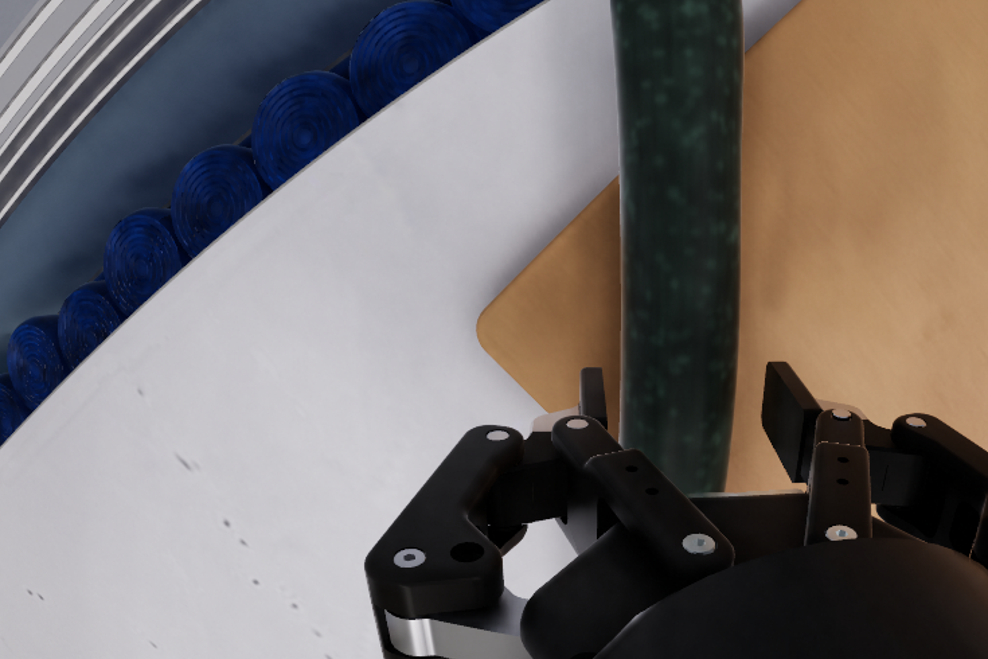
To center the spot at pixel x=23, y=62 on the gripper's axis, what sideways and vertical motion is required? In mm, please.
left: 355 millimeters, up: 136 millimeters
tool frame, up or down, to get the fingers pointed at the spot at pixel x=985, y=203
up
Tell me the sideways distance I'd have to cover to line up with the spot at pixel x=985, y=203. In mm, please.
right: 116 millimeters
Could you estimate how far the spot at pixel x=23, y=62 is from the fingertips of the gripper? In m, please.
around 0.407 meters
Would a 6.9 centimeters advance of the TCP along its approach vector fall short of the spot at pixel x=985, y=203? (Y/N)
N
